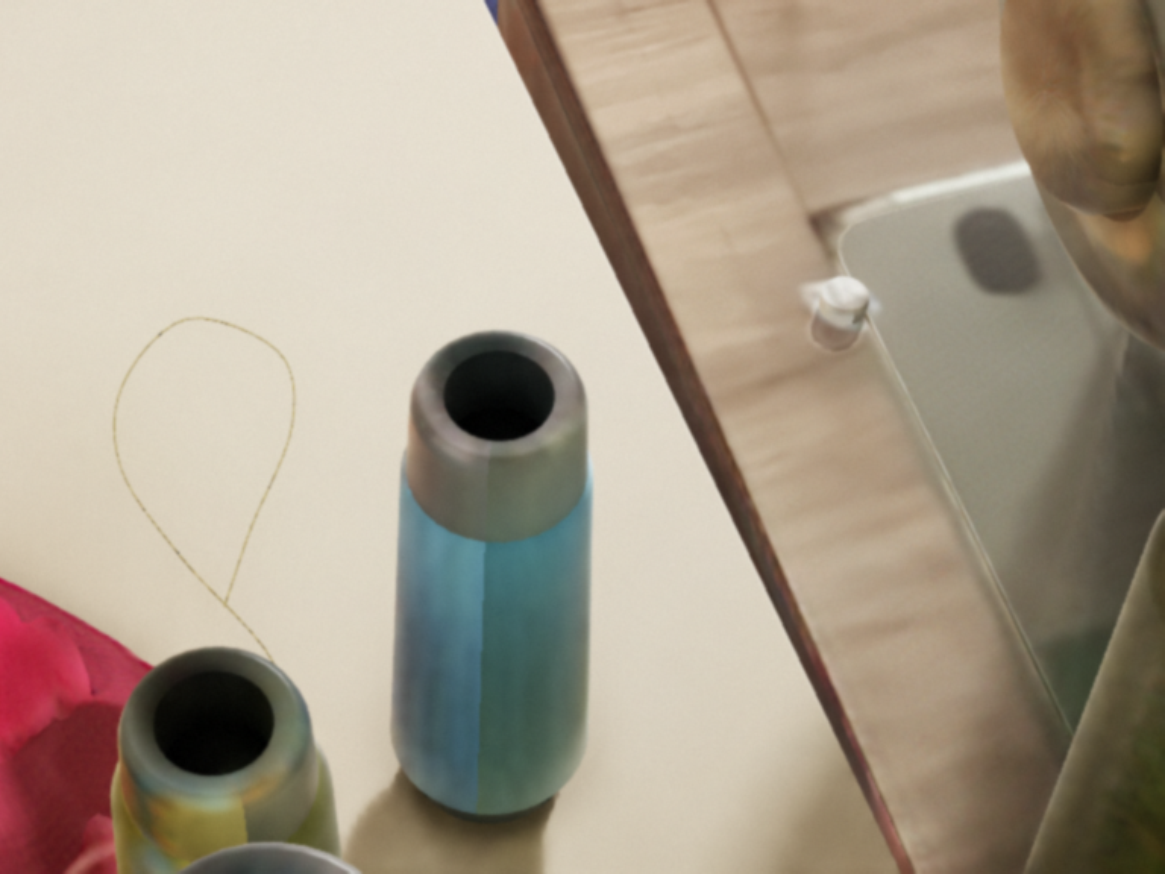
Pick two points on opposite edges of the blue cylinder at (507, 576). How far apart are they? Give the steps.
Physical size: about 3.9 cm
Endpoints: (396, 573), (591, 579)
Size in pixels = sqrt((591 - 396)^2 + (579 - 573)^2) = 195 px
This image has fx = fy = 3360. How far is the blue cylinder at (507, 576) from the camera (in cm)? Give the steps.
Distance from the camera = focal length * physical size / size in pixels = 3360 * 3.9 / 195 = 67.2 cm
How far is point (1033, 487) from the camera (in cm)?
85.6
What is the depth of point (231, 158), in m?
0.86
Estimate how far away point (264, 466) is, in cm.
80.3
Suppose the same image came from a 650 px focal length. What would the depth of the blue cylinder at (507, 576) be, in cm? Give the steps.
Distance from the camera = focal length * physical size / size in pixels = 650 * 3.9 / 195 = 13.0 cm
